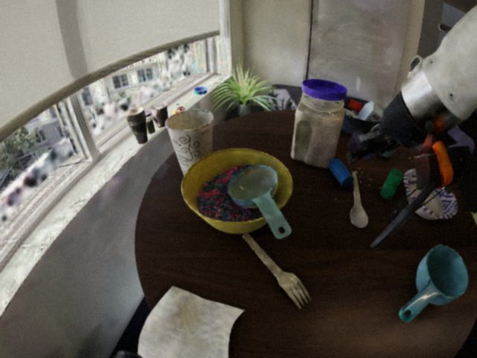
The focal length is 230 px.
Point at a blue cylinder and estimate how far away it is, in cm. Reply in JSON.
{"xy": [343, 177], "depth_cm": 41.6}
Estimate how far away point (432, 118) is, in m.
0.186
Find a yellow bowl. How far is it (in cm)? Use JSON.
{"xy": [207, 165], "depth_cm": 41.2}
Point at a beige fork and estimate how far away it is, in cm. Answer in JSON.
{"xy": [290, 281], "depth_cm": 27.5}
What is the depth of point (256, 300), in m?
0.271
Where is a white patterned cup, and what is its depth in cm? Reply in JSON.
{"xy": [185, 133], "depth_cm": 37.3}
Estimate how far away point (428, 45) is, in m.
1.170
